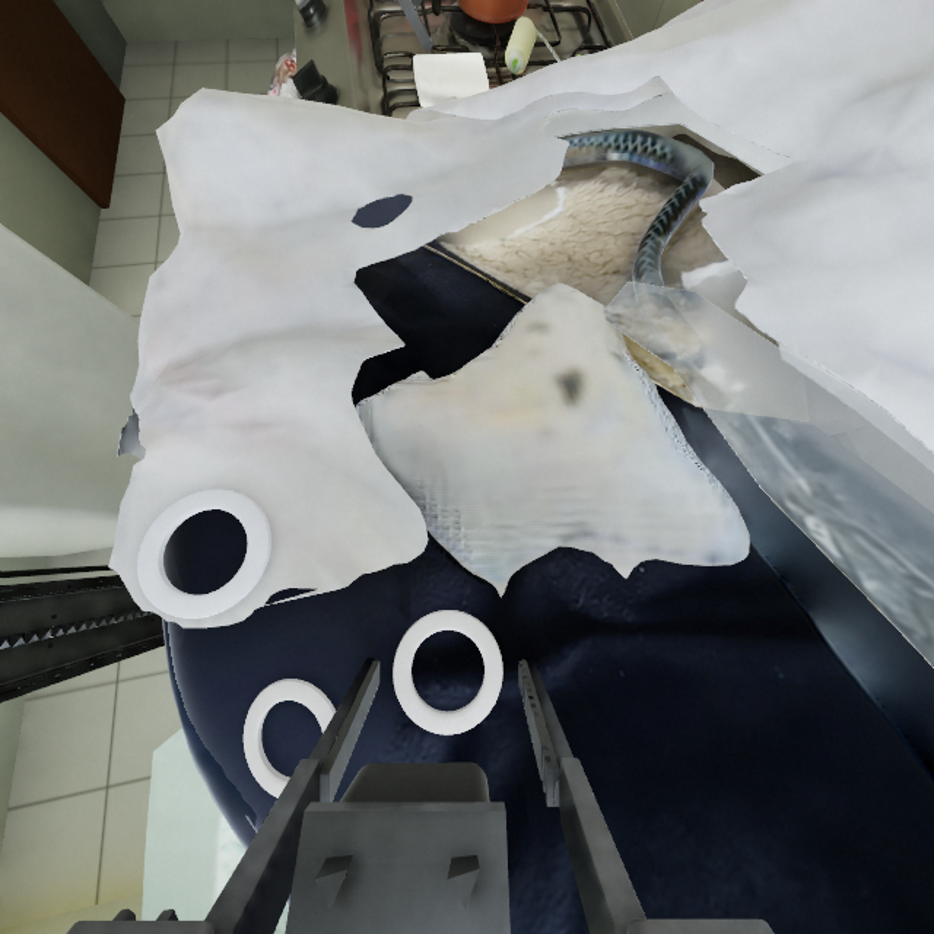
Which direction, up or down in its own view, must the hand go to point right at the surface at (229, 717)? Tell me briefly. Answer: Looks like down.
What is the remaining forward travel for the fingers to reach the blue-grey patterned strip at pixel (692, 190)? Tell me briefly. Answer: 4.4 cm.
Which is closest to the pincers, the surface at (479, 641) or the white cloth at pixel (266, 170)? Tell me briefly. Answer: That would be the surface at (479, 641).
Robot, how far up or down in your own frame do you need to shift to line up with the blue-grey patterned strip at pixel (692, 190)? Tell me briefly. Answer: Just 27.4 cm up.
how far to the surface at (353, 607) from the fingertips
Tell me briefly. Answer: 6.2 cm away.
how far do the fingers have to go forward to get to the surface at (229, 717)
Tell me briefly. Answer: Roughly 1.7 cm.
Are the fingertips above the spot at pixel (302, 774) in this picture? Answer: Yes.
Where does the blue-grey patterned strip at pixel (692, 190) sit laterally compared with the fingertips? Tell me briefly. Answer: It comes to 15.0 cm right.
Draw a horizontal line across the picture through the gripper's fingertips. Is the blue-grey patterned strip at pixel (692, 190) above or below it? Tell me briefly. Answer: In the picture, the blue-grey patterned strip at pixel (692, 190) is above the gripper's fingertips.
